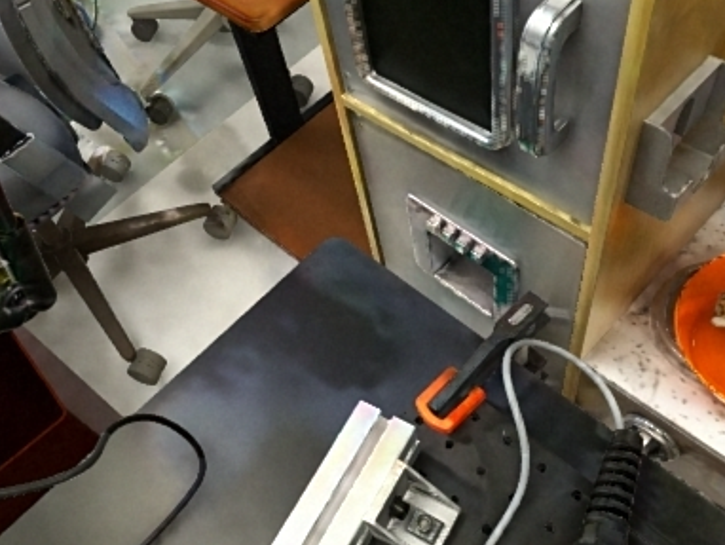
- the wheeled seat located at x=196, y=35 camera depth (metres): 1.806
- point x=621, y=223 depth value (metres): 0.518
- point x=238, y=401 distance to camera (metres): 0.503
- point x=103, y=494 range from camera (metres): 0.478
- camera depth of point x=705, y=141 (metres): 0.500
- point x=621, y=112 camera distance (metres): 0.420
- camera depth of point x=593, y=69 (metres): 0.421
